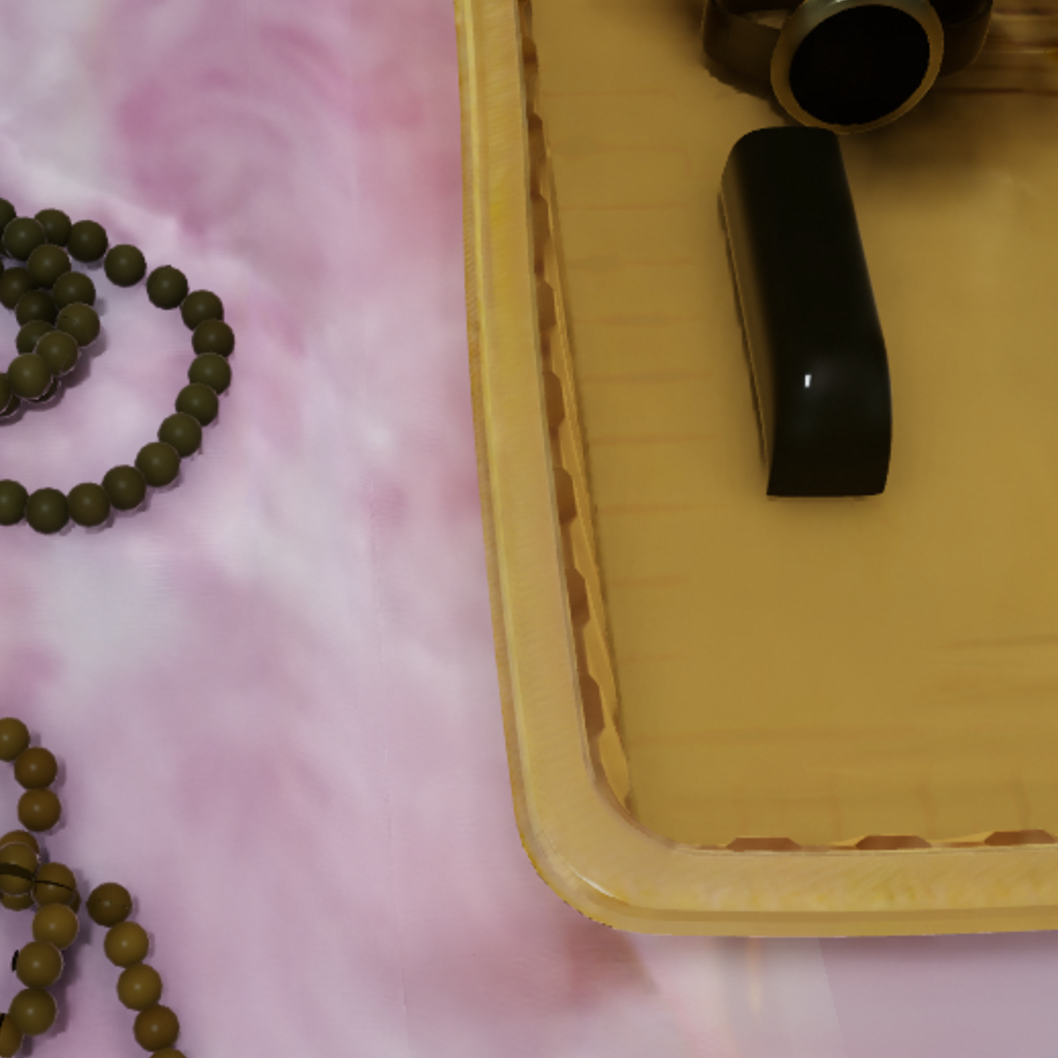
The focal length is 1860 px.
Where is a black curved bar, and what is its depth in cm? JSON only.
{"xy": [808, 361], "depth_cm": 33.7}
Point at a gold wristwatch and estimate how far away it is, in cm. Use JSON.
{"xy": [838, 35], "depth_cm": 37.7}
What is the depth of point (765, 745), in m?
0.324
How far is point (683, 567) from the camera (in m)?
0.341
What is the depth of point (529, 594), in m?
0.265
